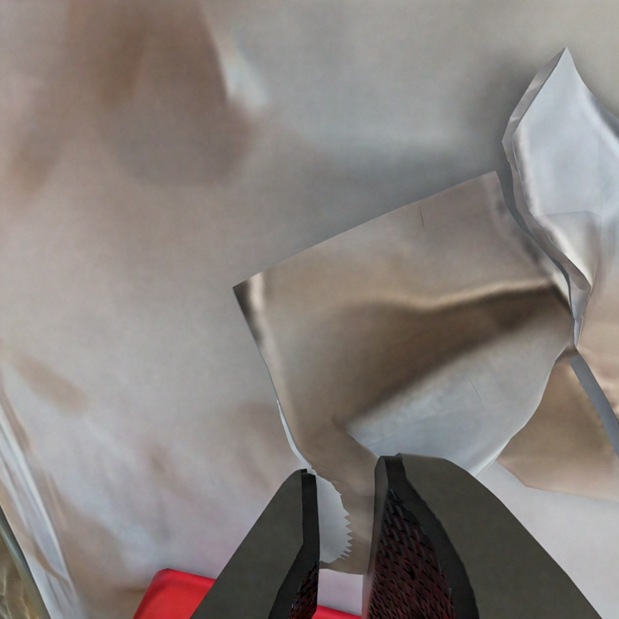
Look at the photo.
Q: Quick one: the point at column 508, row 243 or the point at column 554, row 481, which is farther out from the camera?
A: point at column 554, row 481
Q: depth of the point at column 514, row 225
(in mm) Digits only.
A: 128
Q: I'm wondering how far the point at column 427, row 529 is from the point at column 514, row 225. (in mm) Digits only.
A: 78
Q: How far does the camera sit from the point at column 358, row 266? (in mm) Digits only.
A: 104
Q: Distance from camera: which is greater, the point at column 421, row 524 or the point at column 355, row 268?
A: point at column 355, row 268
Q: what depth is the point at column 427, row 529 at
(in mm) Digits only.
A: 70
